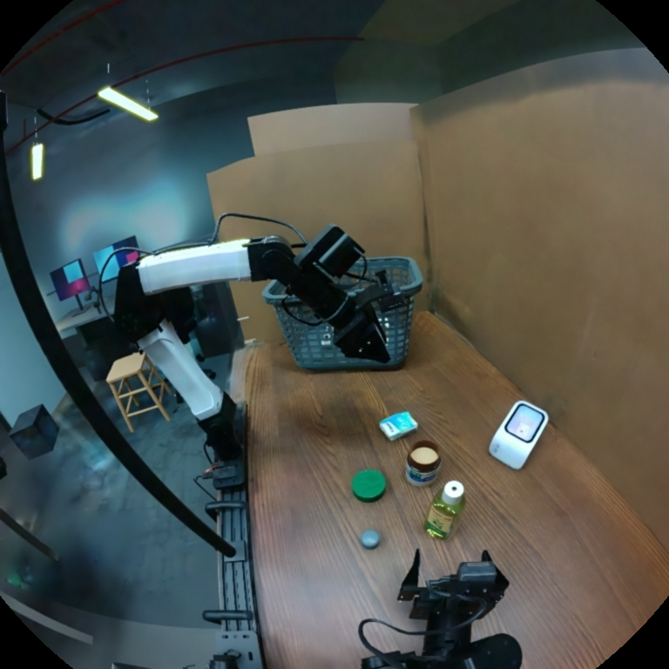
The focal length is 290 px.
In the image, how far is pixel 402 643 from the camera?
0.833 ft

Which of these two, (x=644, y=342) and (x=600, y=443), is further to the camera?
(x=600, y=443)

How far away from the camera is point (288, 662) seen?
23.7 centimetres

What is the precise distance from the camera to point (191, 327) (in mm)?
2059

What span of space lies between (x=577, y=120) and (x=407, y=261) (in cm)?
66.0

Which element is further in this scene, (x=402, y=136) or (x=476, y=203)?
(x=402, y=136)

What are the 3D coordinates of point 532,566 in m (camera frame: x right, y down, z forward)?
(0.341, 0.400, 0.306)

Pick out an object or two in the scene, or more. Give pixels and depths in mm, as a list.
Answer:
- yellow oil bottle (444,520): 363 mm
- jar (428,469): 484 mm
- white electronic gadget (521,444): 480 mm

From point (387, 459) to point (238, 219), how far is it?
33.66 inches

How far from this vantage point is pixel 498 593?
0.734 feet

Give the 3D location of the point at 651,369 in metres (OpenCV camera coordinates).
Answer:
(0.544, 0.061, 0.286)

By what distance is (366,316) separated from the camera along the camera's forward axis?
1.518 feet

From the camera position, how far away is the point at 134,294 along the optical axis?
14.37 inches

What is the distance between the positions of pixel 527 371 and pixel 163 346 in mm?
831

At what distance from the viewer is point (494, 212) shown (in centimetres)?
63.2

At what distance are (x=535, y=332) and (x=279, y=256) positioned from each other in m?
0.61

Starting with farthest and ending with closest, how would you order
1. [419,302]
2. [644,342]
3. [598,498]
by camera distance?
[419,302] > [598,498] > [644,342]

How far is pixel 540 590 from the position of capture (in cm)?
26.2
